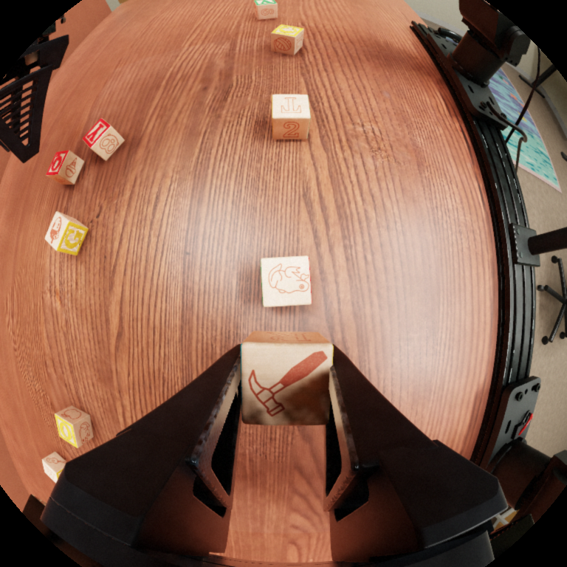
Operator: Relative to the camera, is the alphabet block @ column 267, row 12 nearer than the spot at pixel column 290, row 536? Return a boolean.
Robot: false
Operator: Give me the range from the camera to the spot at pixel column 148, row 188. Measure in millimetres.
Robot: approximately 179 millimetres
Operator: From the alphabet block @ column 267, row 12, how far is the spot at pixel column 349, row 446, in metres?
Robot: approximately 0.452 metres
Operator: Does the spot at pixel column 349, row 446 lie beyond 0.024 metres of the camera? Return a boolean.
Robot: true
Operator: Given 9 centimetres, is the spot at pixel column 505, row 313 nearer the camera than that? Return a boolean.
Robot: false
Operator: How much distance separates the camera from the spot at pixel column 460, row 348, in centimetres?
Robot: approximately 17.2 centimetres
